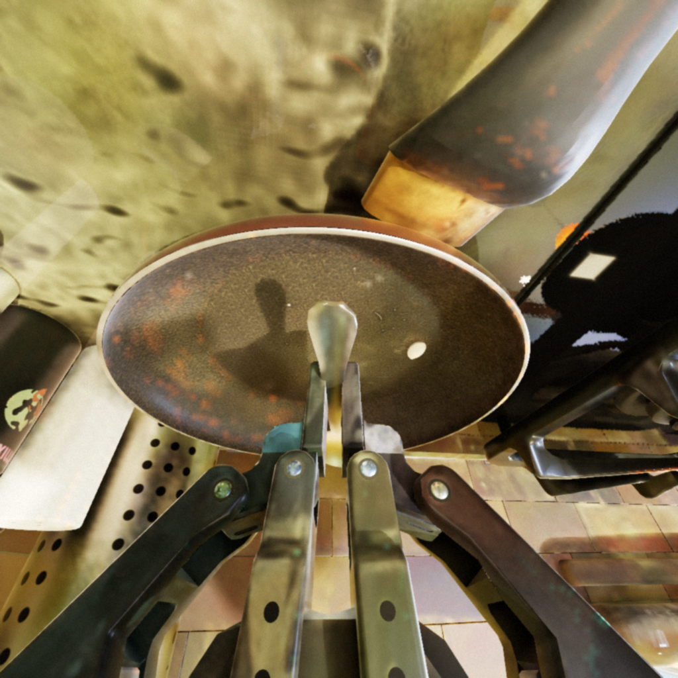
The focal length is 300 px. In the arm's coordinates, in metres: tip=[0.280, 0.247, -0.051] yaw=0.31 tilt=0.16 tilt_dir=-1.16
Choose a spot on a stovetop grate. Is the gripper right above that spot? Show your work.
Stovetop grate: at (512, 446)
Going straight down, the gripper lands at: (333, 306)
Offset right in the image ≈ 0.138 m
Offset up in the image ≈ -0.129 m
Image right, in the arm's axes = (cos(yaw), sin(yaw)) = (cos(0.31), sin(0.31)) = (0.952, 0.305)
Image up, in the arm's axes = (-sin(yaw), cos(yaw)) = (-0.305, 0.952)
Move = offset right * image right + offset up * image up = 0.138 * (0.952, 0.305) + (-0.129) * (-0.305, 0.952) = (0.171, -0.081) m
Target = tip + move = (0.280, 0.247) + (0.171, -0.081) = (0.451, 0.166) m
Length of the move = sqrt(0.171^2 + (-0.081)^2) = 0.189 m
Lined up (within 0.02 m)? 0.189 >= 0.02, so no
